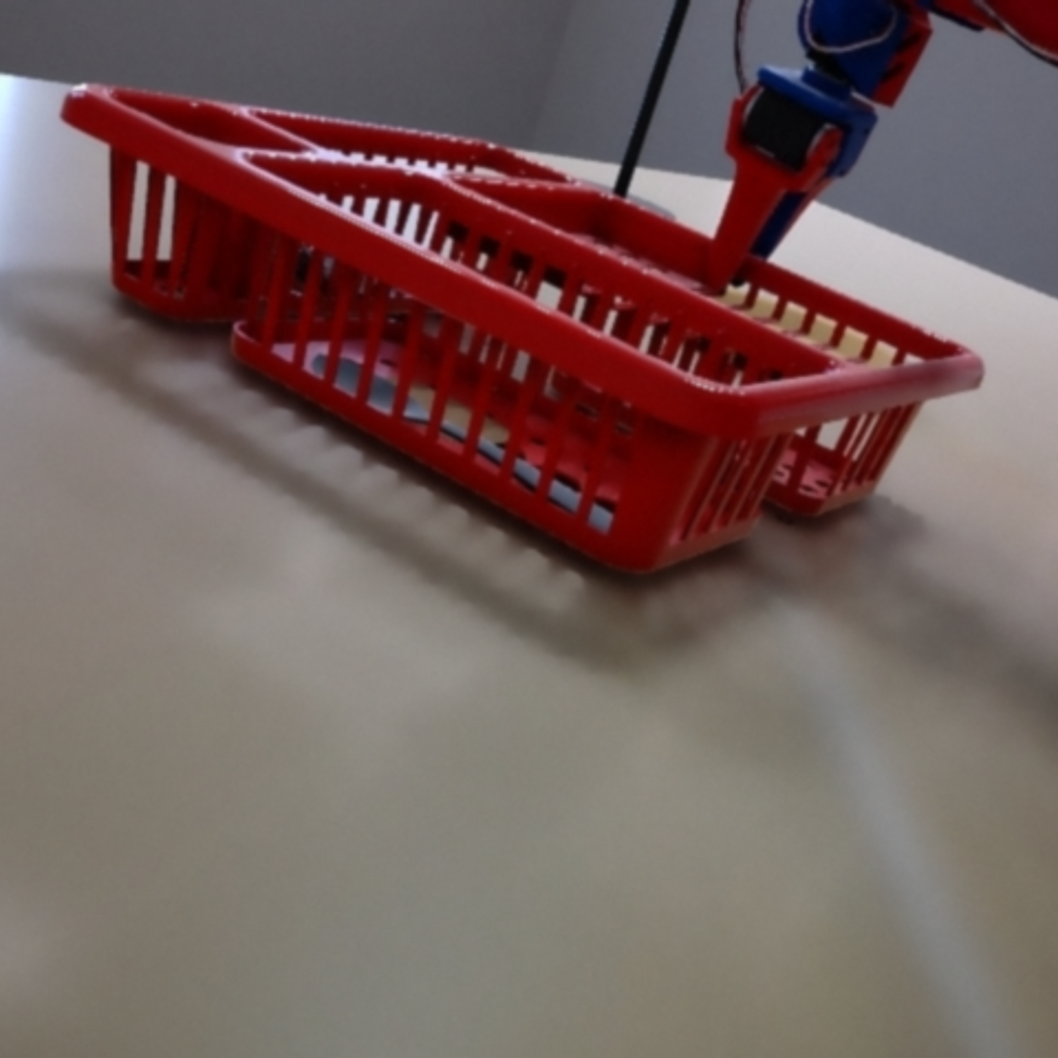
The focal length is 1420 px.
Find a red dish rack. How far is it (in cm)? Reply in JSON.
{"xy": [660, 499], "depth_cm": 42.3}
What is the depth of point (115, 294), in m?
0.53
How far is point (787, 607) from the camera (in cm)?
46.2
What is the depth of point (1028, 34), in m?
0.54
